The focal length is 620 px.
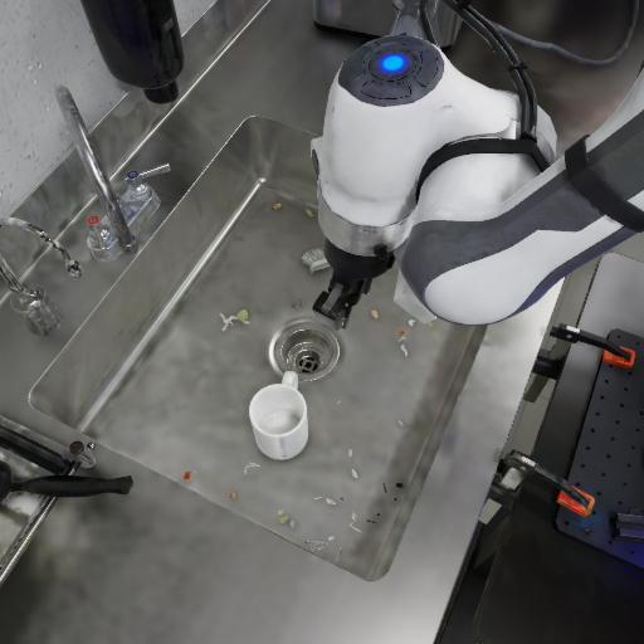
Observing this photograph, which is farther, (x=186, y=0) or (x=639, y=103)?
(x=186, y=0)

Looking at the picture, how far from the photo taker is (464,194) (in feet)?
1.366

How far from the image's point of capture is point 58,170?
0.937 m

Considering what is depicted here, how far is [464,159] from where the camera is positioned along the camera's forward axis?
43.2 centimetres

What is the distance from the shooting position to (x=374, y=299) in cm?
112.1

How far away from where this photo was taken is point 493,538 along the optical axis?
1.357 meters

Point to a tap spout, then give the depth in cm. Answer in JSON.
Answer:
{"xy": [112, 208], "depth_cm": 70.0}

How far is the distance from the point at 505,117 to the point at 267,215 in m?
0.821

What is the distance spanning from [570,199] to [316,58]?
98.1cm

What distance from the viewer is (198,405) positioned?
1021 millimetres

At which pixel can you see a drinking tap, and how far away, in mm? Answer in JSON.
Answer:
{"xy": [38, 316], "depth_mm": 863}

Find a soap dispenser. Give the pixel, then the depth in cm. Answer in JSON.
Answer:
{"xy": [159, 59], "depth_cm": 90.0}

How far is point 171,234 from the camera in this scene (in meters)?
1.040

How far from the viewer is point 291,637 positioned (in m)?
0.695

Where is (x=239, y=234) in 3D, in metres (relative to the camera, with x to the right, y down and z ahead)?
(-0.158, -0.168, 1.197)

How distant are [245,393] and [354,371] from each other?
18.4cm

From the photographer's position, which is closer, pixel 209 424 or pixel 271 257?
pixel 209 424

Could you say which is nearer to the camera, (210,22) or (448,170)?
(448,170)

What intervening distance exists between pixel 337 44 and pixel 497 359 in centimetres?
73.0

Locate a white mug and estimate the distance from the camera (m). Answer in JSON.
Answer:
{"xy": [287, 419], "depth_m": 0.999}

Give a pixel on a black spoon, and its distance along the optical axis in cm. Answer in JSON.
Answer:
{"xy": [61, 488], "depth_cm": 70.3}

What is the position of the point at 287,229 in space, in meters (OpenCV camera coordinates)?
(-0.067, -0.179, 1.203)
